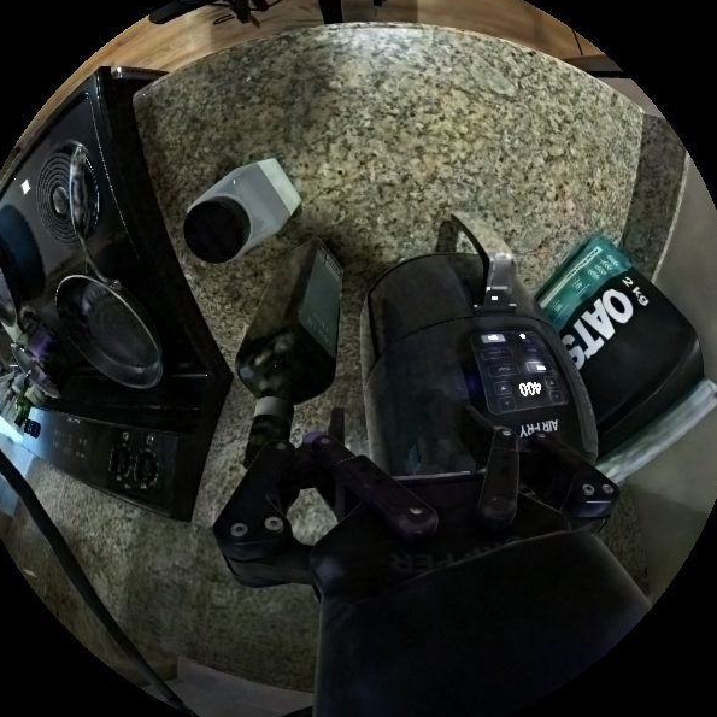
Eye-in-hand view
When the black air fryer at pixel x=448, y=292 and the black frying pan at pixel x=94, y=323 are compared by camera distance, the farther is the black frying pan.
From the camera's viewpoint, the closer of the dark green glass bottle at pixel x=297, y=371 and the spot at x=230, y=164 is the dark green glass bottle at pixel x=297, y=371.
Looking through the camera, the spot at x=405, y=438 is about 8.4in away.
Looking through the camera, the metal pot at pixel x=56, y=366 is about 14.7in away.
